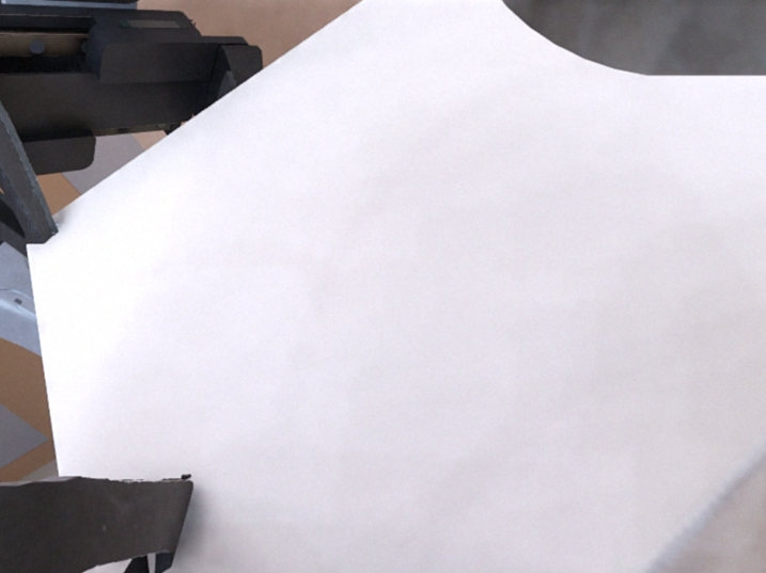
shift to point the jaws at the surface at x=106, y=379 - 8 cm left, then 1 cm up
the surface at x=66, y=431 left/right from fingers - 8 cm left
end effector approach offset of the surface at x=106, y=379 - 3 cm
